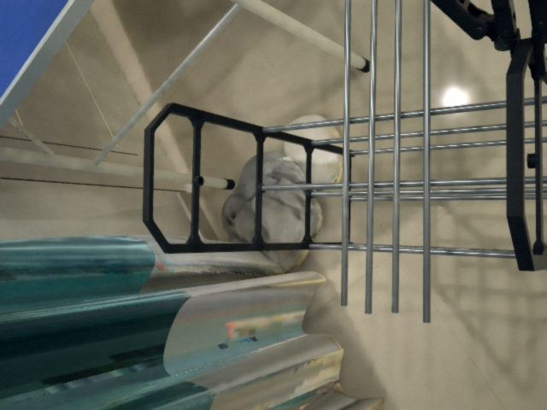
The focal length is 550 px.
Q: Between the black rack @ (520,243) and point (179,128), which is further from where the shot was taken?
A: point (179,128)
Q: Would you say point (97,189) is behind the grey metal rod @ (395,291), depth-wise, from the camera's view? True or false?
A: true
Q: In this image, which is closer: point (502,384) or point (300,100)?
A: point (502,384)
